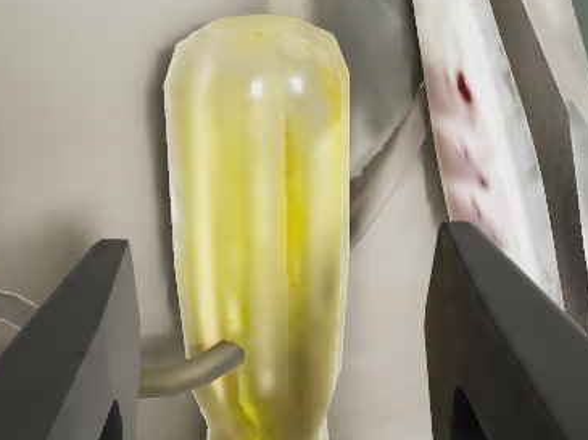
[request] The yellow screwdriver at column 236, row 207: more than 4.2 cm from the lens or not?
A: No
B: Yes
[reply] B
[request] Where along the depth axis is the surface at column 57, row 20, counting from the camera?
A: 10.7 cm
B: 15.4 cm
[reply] A
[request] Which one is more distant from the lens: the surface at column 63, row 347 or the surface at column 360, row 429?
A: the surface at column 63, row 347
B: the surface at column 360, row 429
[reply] B
